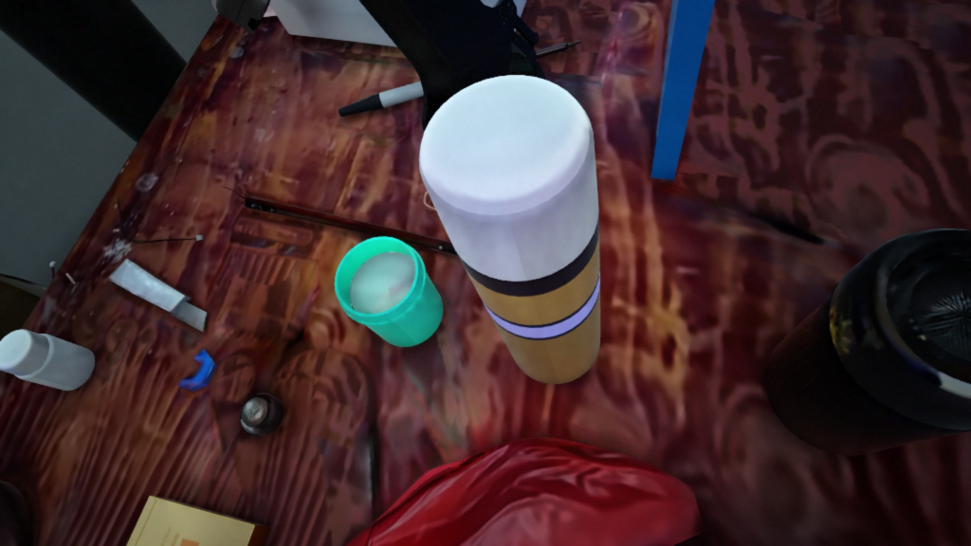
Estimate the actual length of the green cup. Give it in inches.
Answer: ~3.5 in
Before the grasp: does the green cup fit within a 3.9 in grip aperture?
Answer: Yes
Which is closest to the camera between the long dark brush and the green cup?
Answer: The green cup
